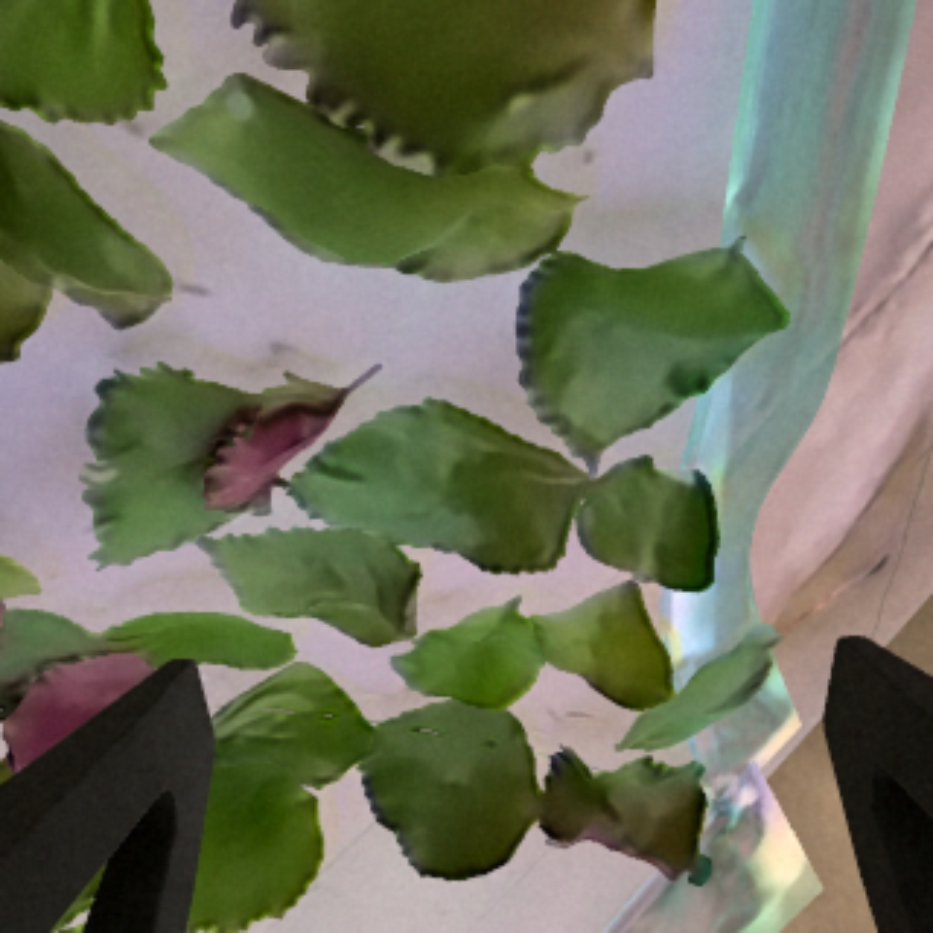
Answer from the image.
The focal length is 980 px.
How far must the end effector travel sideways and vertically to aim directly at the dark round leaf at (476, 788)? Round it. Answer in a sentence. Move 0 cm left and 24 cm down.
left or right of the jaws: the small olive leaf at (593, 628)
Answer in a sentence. It's right for the small olive leaf at (593, 628).
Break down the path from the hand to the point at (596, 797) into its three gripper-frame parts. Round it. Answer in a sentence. I'd say 5 cm right, 25 cm down and 20 cm forward.
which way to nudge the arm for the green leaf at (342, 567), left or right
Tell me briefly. Left!
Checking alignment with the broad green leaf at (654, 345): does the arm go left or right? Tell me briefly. Confirmed: right.
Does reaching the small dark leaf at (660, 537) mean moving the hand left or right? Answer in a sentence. It's right for the small dark leaf at (660, 537).
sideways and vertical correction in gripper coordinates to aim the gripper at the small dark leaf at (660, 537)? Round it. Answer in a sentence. To center the small dark leaf at (660, 537) on the tool axis, the gripper moves 5 cm right and 8 cm down.
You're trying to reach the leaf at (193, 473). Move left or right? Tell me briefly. Left!
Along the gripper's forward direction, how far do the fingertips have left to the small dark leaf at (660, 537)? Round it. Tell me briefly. Still 15 cm.
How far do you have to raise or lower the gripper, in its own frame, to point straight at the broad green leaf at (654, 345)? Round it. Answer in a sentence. For the arm to point straight at the broad green leaf at (654, 345), its up/down shift in the gripper frame is 1 cm down.
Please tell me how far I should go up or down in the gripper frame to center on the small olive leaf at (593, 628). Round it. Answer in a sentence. The up/down offset of the small olive leaf at (593, 628) from the tool axis, in gripper coordinates, is 14 cm down.
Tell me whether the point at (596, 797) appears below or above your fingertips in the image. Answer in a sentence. In the image, the point at (596, 797) is below the fingertips.
